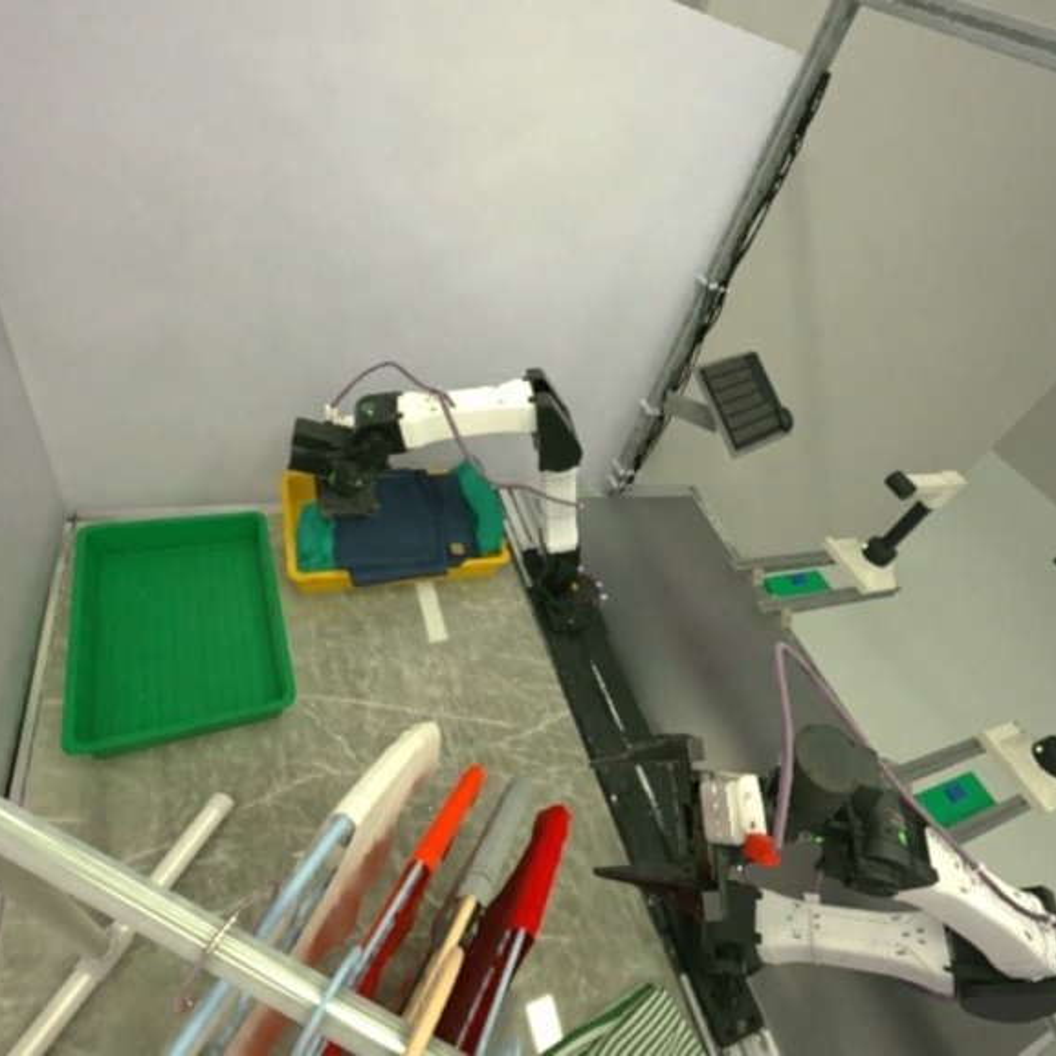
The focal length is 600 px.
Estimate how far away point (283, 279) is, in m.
0.872
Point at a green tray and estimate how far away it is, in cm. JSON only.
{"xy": [138, 626], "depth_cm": 88.8}
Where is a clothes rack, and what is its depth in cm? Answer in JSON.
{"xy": [19, 838], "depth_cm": 26.2}
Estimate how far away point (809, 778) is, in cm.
47.6
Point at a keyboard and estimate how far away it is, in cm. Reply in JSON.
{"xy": [734, 387], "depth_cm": 122.0}
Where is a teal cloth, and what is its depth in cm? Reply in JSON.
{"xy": [494, 519], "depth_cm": 115.6}
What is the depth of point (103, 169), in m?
0.711
